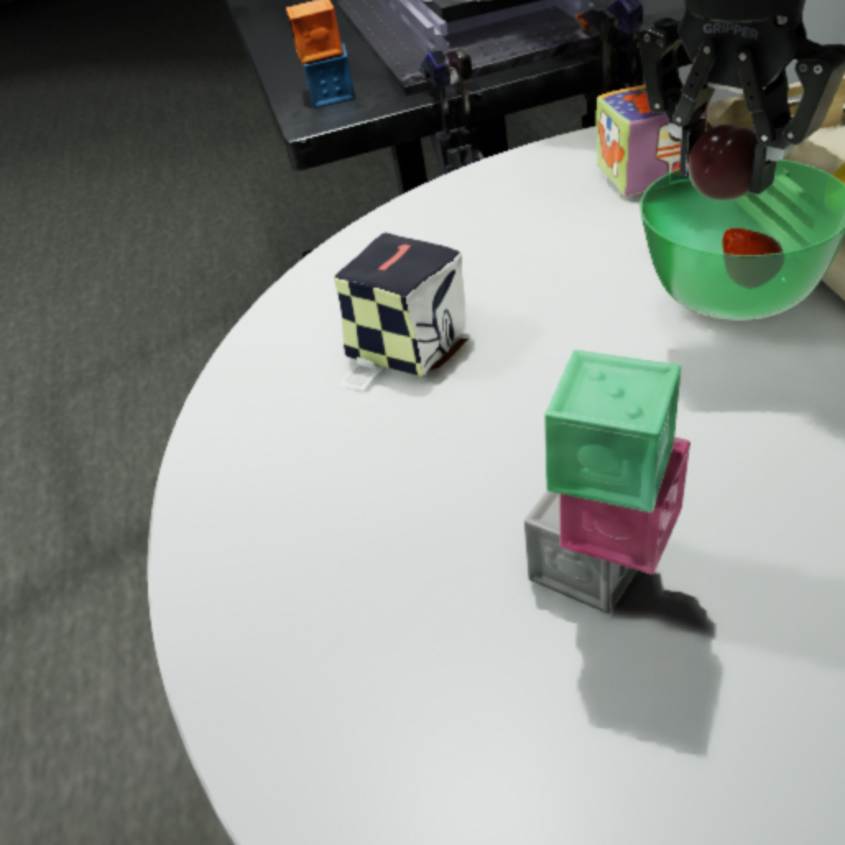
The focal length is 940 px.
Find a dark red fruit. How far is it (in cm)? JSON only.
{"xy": [729, 178], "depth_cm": 65.4}
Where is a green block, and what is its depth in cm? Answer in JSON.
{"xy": [607, 447], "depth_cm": 44.6}
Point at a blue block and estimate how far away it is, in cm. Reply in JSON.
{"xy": [324, 87], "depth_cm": 116.0}
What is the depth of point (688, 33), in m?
0.628
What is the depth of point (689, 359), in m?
0.712
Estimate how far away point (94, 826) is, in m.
1.309
